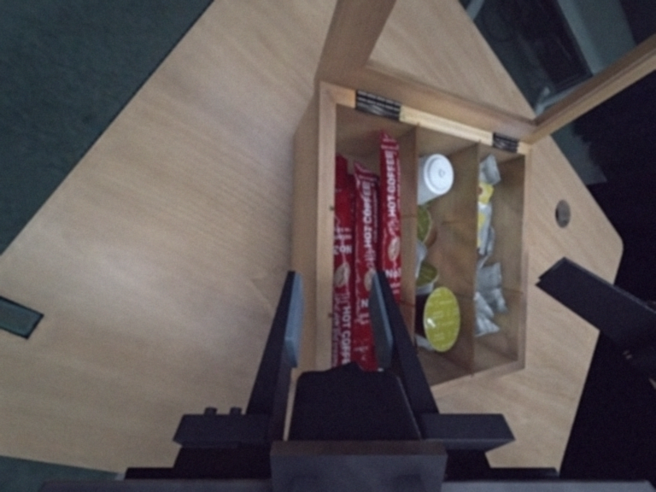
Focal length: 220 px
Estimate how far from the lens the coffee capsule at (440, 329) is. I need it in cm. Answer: About 18.4 centimeters from the camera.
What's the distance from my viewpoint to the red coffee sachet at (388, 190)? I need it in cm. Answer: Approximately 16.3 centimeters.
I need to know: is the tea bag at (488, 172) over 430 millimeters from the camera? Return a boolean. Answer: False
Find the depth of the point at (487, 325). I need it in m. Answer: Somewhere near 0.230 meters.
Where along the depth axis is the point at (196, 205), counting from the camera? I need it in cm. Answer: It's about 18.1 centimeters away.
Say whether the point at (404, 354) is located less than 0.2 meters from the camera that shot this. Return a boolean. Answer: True
